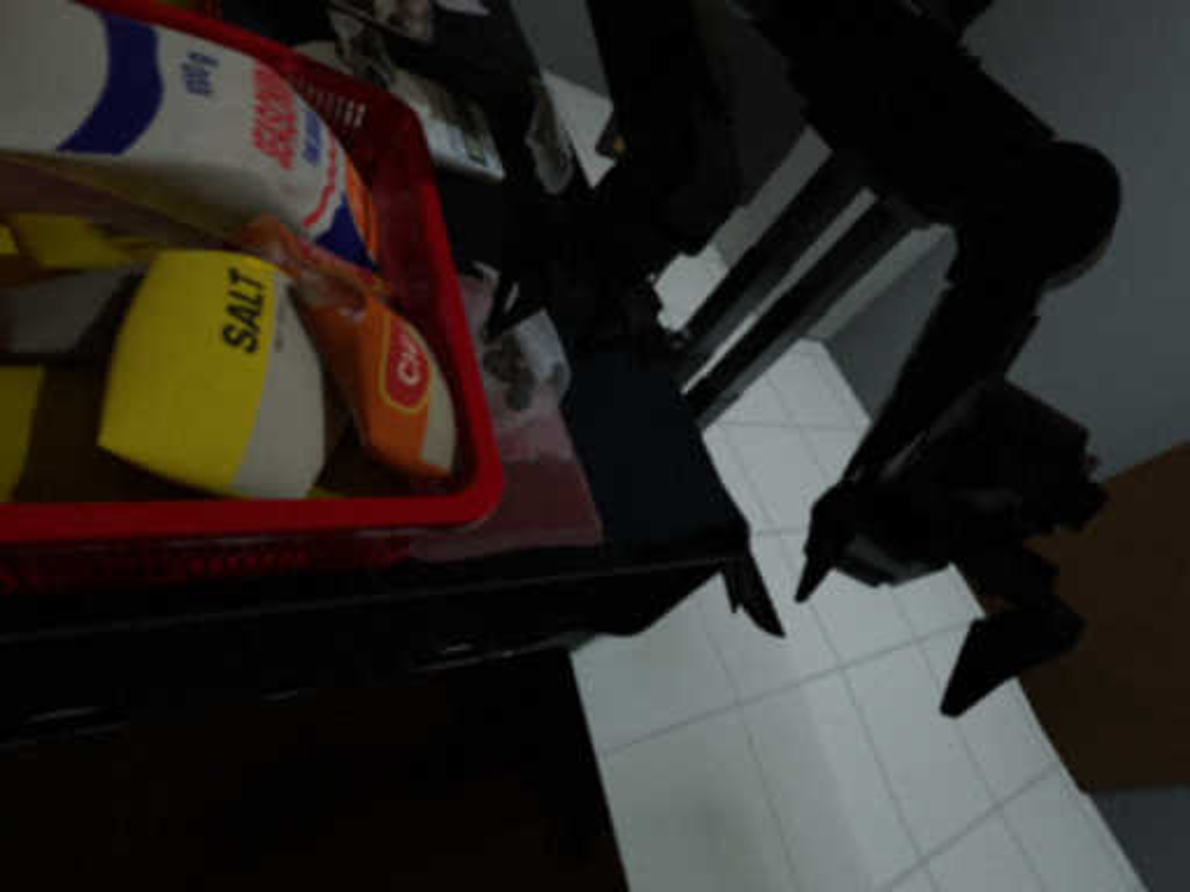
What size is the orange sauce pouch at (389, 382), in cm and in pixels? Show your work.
Real span ≈ 12.9 cm
Edge pixels: (339, 276), (435, 478)
Apparent span = √((435 − 339)² + (478 − 276)²) = 224 px
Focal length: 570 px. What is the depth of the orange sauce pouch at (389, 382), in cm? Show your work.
Distance from the camera = focal length × real span ÷ apparent span = 570 × 12.9 ÷ 224 = 32.8 cm
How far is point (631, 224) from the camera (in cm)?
37.9
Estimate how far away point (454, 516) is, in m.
0.292
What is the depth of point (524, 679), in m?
0.479
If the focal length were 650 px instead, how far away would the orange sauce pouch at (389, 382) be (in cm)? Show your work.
Distance from the camera = focal length × real span ÷ apparent span = 650 × 12.9 ÷ 224 = 37.4 cm
